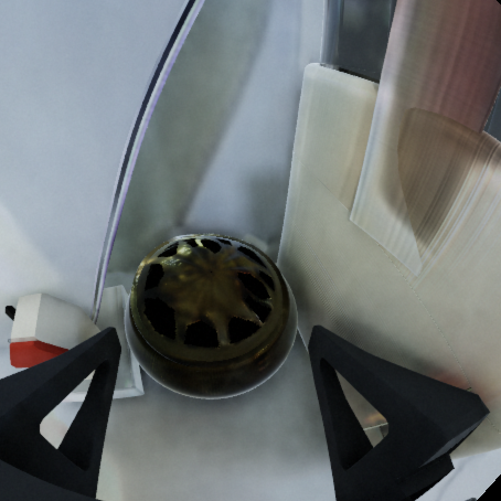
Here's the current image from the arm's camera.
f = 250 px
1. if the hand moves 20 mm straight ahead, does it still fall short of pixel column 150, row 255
Yes
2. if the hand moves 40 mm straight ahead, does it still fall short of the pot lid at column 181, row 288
No
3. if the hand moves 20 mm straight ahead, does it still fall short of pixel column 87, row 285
No
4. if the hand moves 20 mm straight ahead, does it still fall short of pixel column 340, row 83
No
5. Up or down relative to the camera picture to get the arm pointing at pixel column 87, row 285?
up
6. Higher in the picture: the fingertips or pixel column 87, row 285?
Pixel column 87, row 285
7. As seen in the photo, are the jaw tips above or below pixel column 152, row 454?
Above
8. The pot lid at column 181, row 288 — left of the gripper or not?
Yes
